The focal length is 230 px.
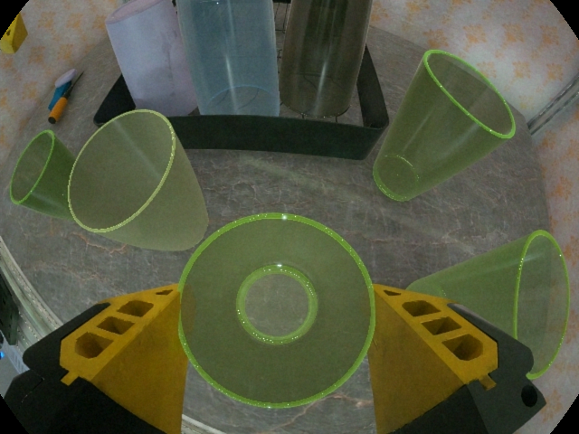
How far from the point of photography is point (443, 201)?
23.4 cm

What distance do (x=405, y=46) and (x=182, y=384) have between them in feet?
1.87

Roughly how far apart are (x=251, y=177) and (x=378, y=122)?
0.443 ft

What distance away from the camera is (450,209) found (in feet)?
0.76

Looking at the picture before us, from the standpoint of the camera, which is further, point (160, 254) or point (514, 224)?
point (514, 224)

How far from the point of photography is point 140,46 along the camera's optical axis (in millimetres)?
129

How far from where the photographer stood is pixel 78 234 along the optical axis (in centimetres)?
19.6

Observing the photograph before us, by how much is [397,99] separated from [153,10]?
1.035 feet

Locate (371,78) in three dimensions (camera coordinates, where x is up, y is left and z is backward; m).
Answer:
(0.147, -0.087, -0.208)

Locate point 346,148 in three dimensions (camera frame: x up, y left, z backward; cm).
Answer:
(6.1, -5.1, -19.9)

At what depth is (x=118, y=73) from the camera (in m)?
0.28

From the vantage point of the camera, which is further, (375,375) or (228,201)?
(228,201)

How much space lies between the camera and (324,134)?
0.18 meters

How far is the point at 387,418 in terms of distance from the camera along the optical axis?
0.05 meters

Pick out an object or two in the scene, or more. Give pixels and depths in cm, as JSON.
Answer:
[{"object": "green clear cup", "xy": [445, 133], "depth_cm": 11.8}, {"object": "black wire dish rack", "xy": [289, 131], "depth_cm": 18.1}, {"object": "screwdriver", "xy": [56, 109], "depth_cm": 23.8}]

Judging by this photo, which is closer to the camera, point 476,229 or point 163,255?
point 163,255

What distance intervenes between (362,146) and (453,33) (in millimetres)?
436

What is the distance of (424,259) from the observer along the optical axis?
0.21m
